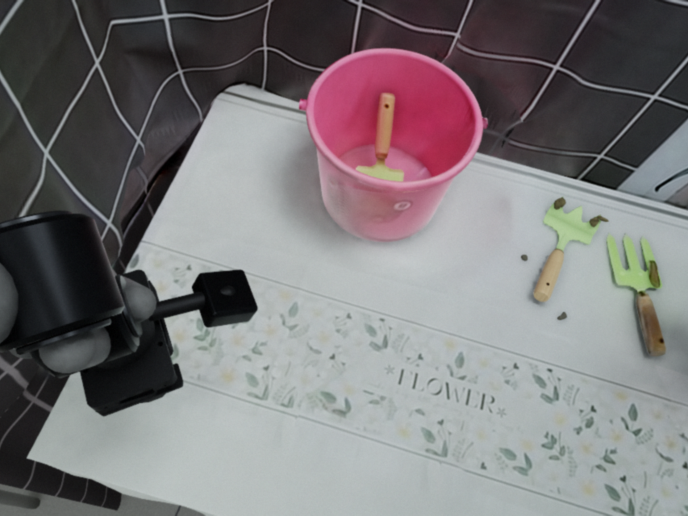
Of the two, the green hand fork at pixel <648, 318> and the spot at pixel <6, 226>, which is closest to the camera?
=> the spot at pixel <6, 226>
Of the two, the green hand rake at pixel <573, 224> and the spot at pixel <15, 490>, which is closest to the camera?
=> the green hand rake at pixel <573, 224>
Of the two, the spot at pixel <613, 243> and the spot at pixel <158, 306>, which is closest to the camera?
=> the spot at pixel <158, 306>
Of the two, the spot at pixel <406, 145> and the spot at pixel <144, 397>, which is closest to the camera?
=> the spot at pixel <144, 397>
